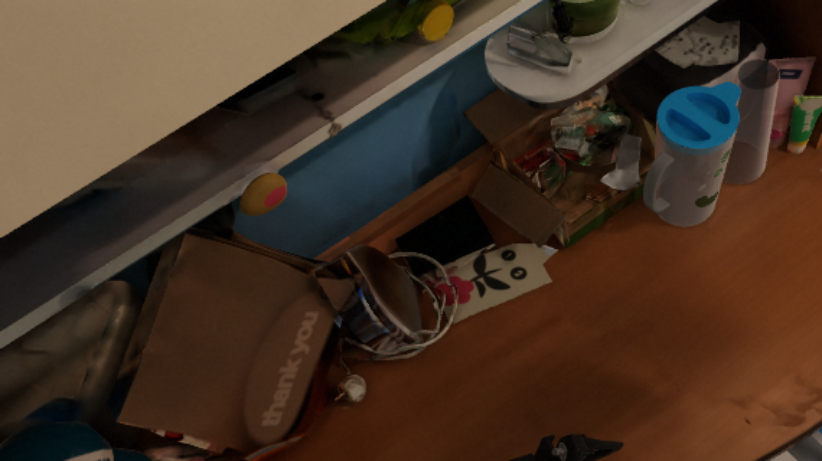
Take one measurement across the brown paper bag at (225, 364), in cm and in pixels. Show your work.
Physical span ≈ 29.1 cm
Edge pixels: (198, 446), (266, 246)
Span in the image = √((266 − 198)² + (446 − 246)²) = 211 px
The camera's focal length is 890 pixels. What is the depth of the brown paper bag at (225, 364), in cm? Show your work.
Depth = focal length × physical span ÷ span in the image = 890 × 29.1 ÷ 211 = 122.7 cm
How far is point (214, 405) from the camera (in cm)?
119.2
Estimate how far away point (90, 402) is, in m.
1.203
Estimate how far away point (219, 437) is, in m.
1.211
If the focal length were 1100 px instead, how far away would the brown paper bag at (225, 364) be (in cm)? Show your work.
Depth = focal length × physical span ÷ span in the image = 1100 × 29.1 ÷ 211 = 151.7 cm
